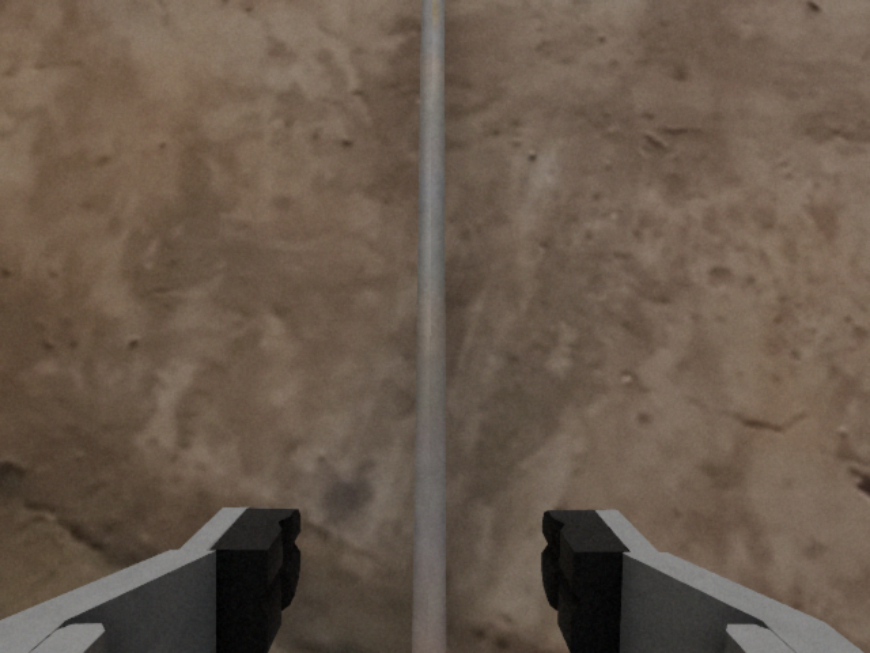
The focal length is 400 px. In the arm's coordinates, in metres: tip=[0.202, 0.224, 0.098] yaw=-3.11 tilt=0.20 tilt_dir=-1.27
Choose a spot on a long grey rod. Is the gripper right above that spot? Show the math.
Long grey rod: at (434, 402)
Spot straight below the gripper: (431, 481)
Offset right in the picture ≈ 0.001 m
Offset up in the picture ≈ 0.027 m
Picture right, in the arm's axes = (cos(yaw), sin(yaw)) = (cos(-3.11), sin(-3.11)) = (-1.000, -0.032)
Picture up, in the arm's axes = (-sin(yaw), cos(yaw)) = (0.032, -1.000)
Move = offset right * picture right + offset up * picture up = 0.001 * (-1.000, -0.032) + 0.027 * (0.032, -1.000) = (0.000, -0.027) m
Target = tip + move = (0.202, 0.224) + (0.000, -0.027) = (0.202, 0.197) m
Distance to move = sqrt(0.000^2 + (-0.027)^2) = 0.027 m
Lined up (within 0.02 m)? 0.027 >= 0.02, so no
